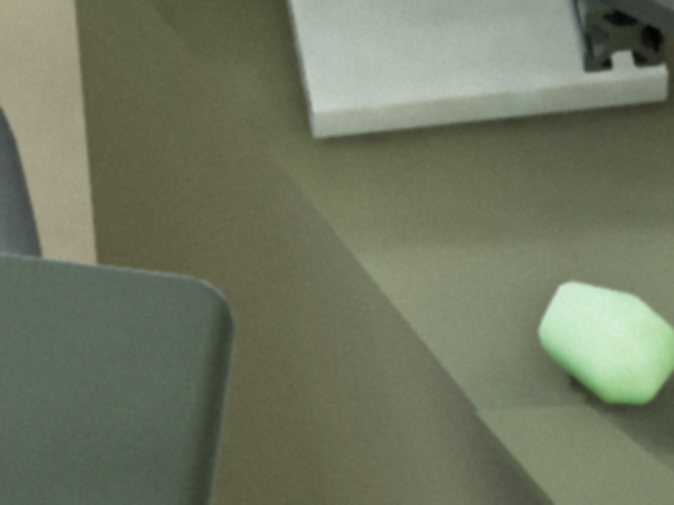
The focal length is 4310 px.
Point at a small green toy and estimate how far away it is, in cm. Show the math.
Pixel: (625, 354)
Endpoints: (554, 294), (662, 384)
Apparent span = sqrt((662 - 554)^2 + (384 - 294)^2) = 141 px
Real span: about 4.2 cm
Distance from the camera = focal length * real span / apparent span = 4310 * 4.2 / 141 = 128.4 cm
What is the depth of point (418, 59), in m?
1.328
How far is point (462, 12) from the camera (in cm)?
134.4
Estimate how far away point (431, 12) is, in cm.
134.4
